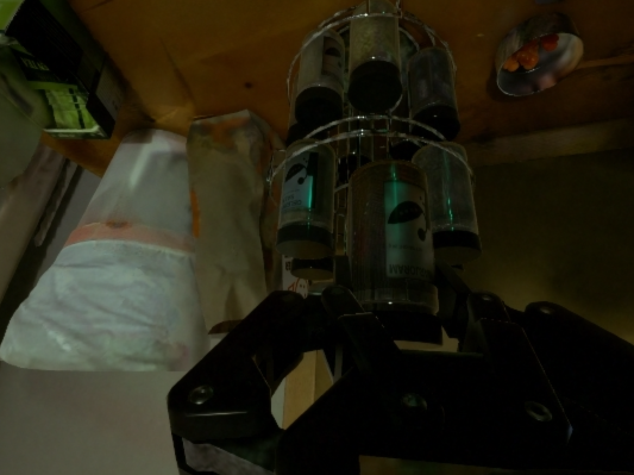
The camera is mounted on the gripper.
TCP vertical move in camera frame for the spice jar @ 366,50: Up
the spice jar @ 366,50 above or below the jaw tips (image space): Above
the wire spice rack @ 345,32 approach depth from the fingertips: 21.4 cm
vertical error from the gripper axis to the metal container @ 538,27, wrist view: Up: 15.9 cm
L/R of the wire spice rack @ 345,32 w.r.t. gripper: Left
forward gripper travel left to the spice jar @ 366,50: 13.9 cm
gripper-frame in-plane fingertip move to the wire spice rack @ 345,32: Left: 1.9 cm / up: 16.2 cm
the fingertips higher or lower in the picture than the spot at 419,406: Higher
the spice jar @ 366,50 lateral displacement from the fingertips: Left: 0.4 cm
